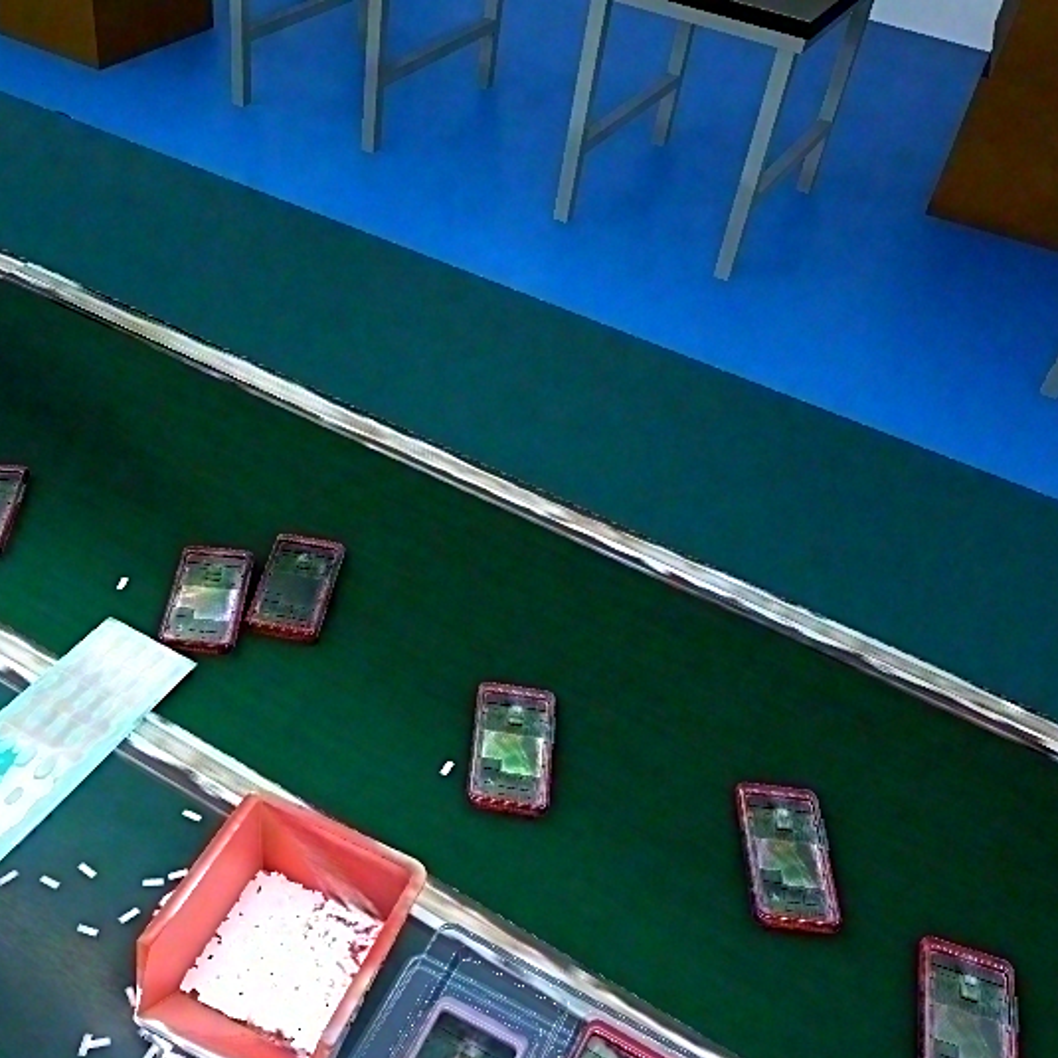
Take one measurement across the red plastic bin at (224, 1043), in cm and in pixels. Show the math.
Real span ≈ 13.5 cm
Edges: (176, 887), (365, 990)
Apparent span = sqrt((365 - 176)^2 + (990 - 887)^2) = 215 px
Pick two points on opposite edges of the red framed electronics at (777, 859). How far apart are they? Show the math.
Real span ≈ 6.7 cm
Edges: (745, 864), (828, 852)
Apparent span = sqrt((828 - 745)^2 + (864 - 852)^2) = 84 px
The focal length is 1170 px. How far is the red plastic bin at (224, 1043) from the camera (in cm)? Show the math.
Depth = focal length * real span / apparent span = 1170 * 13.5 / 215 = 73.5 cm
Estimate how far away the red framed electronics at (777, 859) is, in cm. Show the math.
Depth = focal length * real span / apparent span = 1170 * 6.7 / 84 = 93.3 cm
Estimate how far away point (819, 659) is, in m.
1.055
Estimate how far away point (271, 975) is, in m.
0.768
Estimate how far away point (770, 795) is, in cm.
92.4
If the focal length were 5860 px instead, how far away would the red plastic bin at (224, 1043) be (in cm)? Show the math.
Depth = focal length * real span / apparent span = 5860 * 13.5 / 215 = 368.0 cm
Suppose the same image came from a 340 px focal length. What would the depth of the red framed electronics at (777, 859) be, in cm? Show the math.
Depth = focal length * real span / apparent span = 340 * 6.7 / 84 = 27.1 cm
